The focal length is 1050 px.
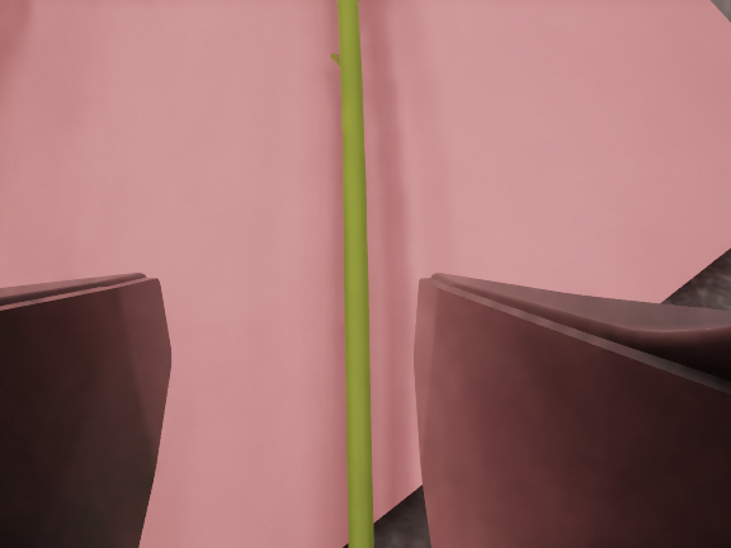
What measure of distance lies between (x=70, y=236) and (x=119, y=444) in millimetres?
151

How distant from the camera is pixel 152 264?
22.5 centimetres

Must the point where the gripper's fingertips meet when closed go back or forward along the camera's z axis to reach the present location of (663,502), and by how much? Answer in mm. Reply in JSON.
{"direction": "back", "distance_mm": 70}

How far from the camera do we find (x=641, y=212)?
24.5 cm

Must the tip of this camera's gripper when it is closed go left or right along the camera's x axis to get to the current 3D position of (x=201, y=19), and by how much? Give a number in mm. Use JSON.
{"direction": "left", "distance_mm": 32}

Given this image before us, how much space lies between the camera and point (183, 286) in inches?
8.83

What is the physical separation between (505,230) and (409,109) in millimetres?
38

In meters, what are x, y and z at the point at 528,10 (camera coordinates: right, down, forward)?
(0.041, -0.066, 0.266)

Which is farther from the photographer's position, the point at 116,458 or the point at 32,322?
the point at 116,458

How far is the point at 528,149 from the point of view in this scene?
0.25 metres

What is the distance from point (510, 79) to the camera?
0.26 m

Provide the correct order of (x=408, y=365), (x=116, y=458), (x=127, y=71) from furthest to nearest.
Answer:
(x=127, y=71) > (x=408, y=365) > (x=116, y=458)

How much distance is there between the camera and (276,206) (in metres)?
0.23

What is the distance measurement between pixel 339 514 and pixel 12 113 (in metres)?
0.12

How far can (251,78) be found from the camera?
24.8 centimetres

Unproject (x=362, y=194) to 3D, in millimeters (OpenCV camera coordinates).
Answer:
(-1, -16, 210)

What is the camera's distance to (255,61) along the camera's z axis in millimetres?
250

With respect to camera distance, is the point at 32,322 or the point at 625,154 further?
the point at 625,154

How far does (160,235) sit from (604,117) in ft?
0.36

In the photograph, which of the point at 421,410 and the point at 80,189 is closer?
the point at 421,410

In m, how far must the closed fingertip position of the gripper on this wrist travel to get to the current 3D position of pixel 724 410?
0.08

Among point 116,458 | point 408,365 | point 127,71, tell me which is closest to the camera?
point 116,458

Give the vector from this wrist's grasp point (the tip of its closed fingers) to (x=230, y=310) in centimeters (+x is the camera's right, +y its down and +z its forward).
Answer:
(-2.2, 0.4, 12.2)

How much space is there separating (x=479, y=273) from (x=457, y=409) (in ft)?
0.53

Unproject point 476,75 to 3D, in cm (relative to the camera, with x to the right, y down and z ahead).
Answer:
(2.7, -4.8, 25.6)

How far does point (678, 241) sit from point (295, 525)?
0.357 ft

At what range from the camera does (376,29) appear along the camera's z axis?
25.8cm
